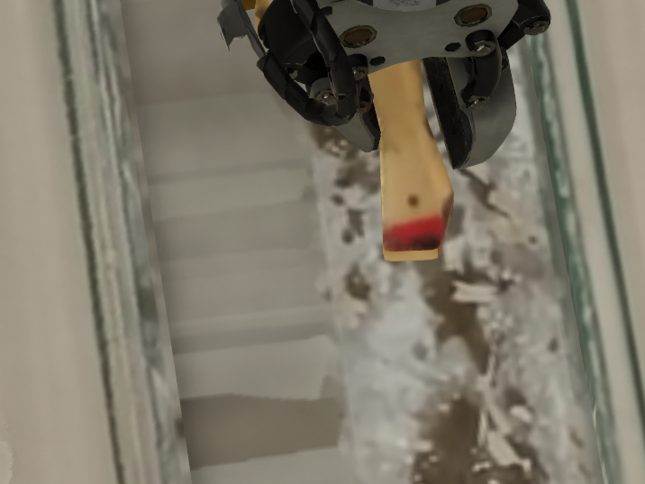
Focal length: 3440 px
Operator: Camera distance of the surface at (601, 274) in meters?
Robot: ~1.26 m
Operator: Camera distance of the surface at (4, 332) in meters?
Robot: ~1.25 m
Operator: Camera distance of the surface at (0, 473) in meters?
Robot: ~1.22 m
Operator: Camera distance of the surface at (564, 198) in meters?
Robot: ~1.28 m
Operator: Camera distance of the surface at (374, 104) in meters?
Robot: ~1.23 m
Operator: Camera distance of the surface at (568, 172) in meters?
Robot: ~1.28 m
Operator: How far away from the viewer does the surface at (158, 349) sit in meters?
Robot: ~1.25 m
